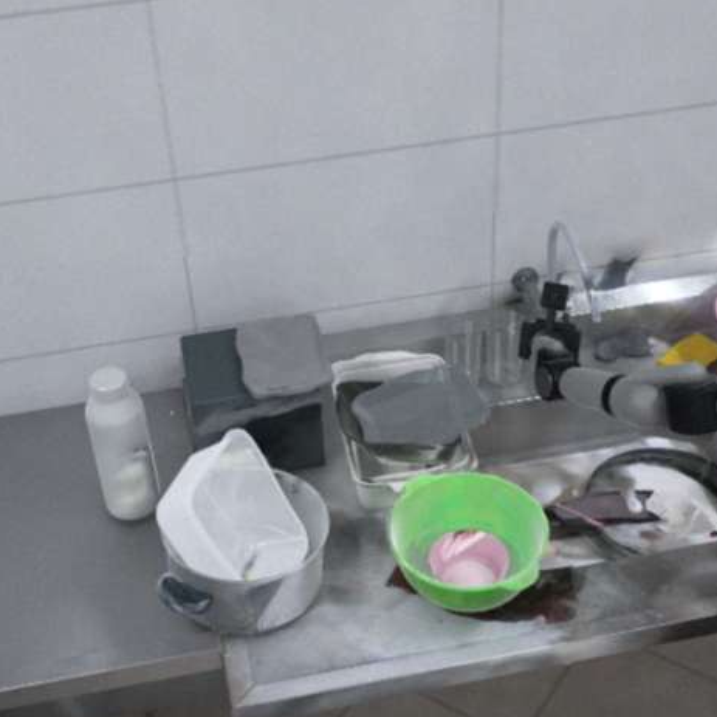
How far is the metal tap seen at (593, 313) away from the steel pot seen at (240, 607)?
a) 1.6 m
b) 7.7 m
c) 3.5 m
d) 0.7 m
d
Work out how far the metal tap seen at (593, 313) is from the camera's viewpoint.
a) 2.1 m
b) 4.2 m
a
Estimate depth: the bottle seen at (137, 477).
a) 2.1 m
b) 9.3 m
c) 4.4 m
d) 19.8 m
a
